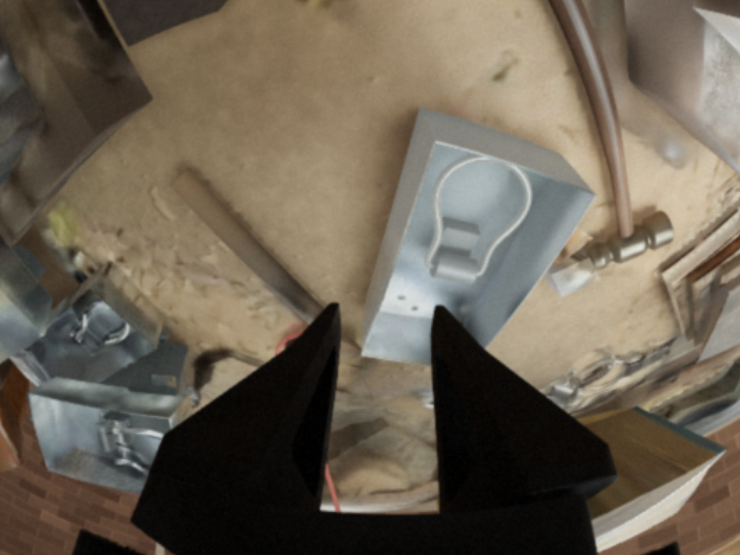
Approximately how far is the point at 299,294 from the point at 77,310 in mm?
301

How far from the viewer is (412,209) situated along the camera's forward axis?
0.550 ft

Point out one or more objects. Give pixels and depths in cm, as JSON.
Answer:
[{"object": "silver box", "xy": [504, 194], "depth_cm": 21.2}]

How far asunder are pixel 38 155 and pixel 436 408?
0.867 ft

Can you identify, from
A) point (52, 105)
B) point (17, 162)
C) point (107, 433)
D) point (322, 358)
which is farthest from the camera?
point (107, 433)

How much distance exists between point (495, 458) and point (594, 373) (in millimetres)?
448

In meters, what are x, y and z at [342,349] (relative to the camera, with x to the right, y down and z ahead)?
(-0.025, 0.067, 0.306)

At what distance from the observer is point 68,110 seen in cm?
11.3

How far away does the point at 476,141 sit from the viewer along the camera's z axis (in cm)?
15.6

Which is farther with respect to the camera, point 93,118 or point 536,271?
point 536,271

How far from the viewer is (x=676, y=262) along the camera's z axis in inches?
8.99

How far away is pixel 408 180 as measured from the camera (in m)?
0.186

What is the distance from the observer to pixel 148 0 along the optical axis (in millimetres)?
117

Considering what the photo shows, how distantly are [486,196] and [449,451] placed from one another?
174mm

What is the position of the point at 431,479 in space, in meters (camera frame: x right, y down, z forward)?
(0.107, 0.345, 0.498)

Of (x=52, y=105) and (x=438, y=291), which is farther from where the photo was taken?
(x=438, y=291)

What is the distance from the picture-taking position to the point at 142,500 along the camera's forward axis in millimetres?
35

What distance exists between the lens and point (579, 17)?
0.365 ft
